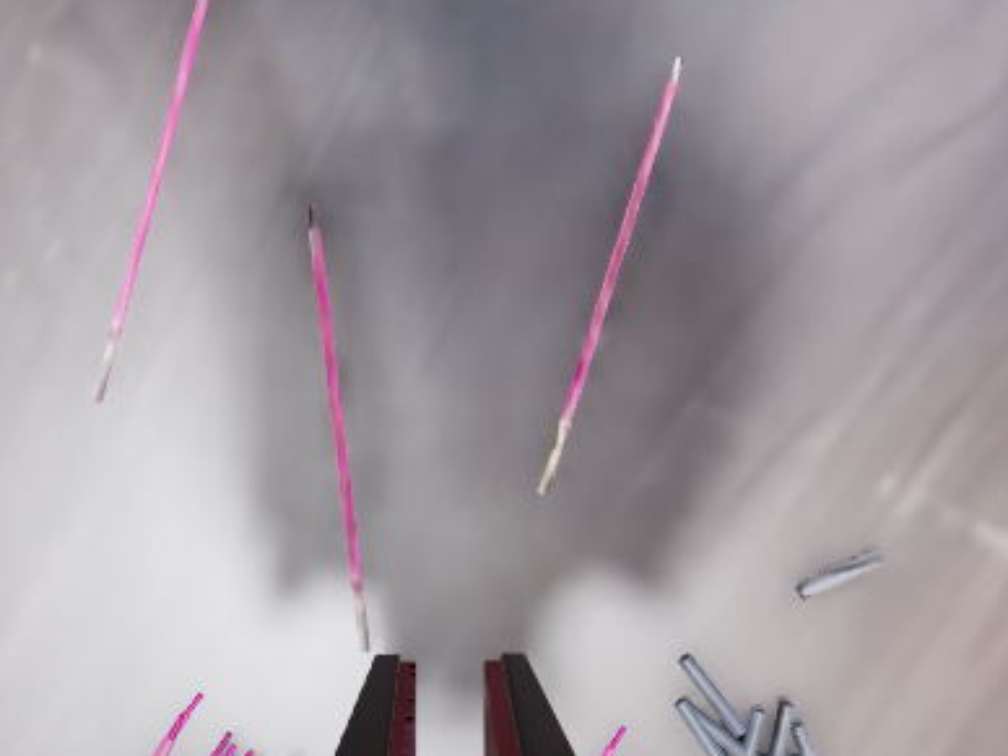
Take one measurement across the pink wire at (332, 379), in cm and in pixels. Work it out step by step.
Physical span ~ 9.3 cm
Edge pixels: (311, 203), (365, 651)
Apparent span = sqrt((365 - 311)**2 + (651 - 203)**2) = 451 px
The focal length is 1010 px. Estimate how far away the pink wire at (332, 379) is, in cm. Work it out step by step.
Depth = focal length * physical span / apparent span = 1010 * 9.3 / 451 = 20.8 cm
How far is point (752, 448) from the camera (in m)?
0.213
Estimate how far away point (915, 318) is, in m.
0.213
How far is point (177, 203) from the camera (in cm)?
20.6
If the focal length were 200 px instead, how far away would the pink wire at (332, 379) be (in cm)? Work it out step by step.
Depth = focal length * physical span / apparent span = 200 * 9.3 / 451 = 4.1 cm
